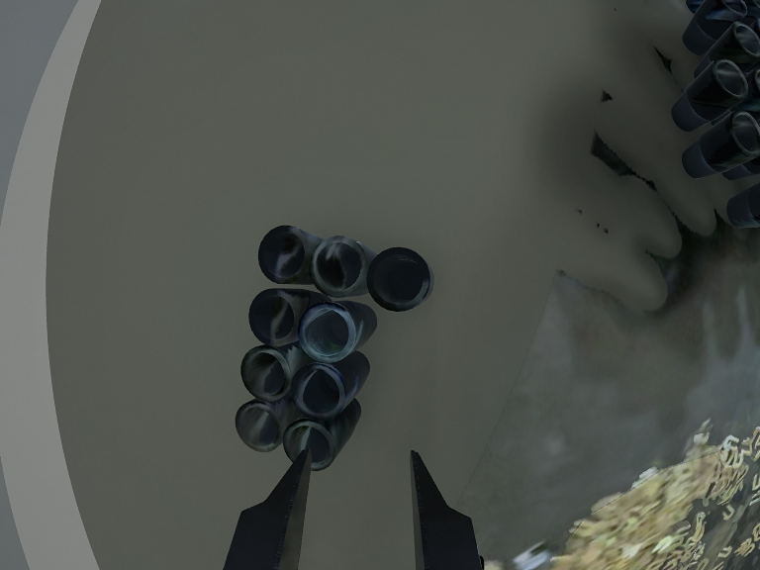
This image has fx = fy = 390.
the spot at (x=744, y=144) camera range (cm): 12.0
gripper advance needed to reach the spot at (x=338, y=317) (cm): 7.0
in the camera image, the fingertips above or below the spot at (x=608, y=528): above
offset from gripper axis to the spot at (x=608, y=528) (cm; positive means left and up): (-13.6, -9.2)
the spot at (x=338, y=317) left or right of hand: left
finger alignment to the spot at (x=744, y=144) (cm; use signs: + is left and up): (-18.5, 11.7)
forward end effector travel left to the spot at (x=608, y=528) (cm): 1.1
